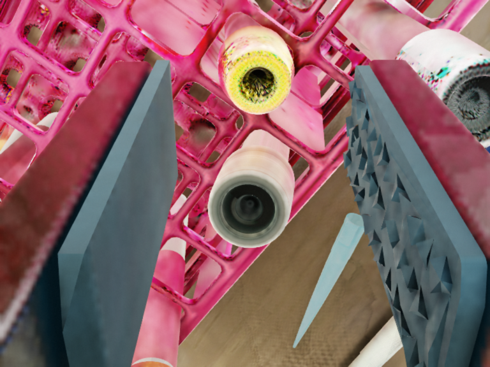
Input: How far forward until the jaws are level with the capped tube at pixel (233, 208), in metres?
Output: 0.005 metres
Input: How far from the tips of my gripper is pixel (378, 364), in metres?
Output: 0.175 metres
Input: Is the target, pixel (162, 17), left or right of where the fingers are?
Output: Left
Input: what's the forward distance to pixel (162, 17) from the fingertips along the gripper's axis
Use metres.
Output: 0.066 metres
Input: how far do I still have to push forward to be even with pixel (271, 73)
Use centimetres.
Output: 2.6 centimetres
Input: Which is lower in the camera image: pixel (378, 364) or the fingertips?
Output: Pixel (378, 364)
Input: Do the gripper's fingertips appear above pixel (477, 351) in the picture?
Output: Yes
